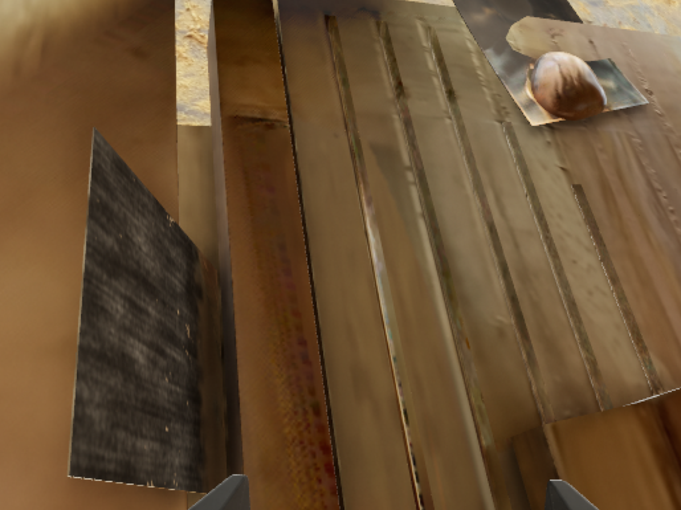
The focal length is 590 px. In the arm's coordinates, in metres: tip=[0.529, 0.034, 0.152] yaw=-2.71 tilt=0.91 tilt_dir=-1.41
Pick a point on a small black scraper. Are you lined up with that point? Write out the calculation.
Small black scraper: at (121, 383)
Going straight down, the gripper lands: below the picture
Gap right in the picture ≈ -0.057 m
Gap up in the picture ≈ 0.029 m
Picture right, in the arm's axes = (cos(yaw), sin(yaw)) = (cos(-2.71), sin(-2.71)) = (-0.908, -0.418)
Picture up, in the arm's axes = (-sin(yaw), cos(yaw)) = (0.418, -0.908)
Move = gap right × picture right + gap up × picture up = -0.057 × (-0.908, -0.418) + 0.029 × (0.418, -0.908) = (0.064, -0.003) m
Target = tip + move = (0.529, 0.034) + (0.064, -0.003) = (0.593, 0.031) m
Length of the move = √(0.064² + (-0.003)²) = 0.064 m
Lined up (within 0.02 m)? 0.064 ≥ 0.02, so no
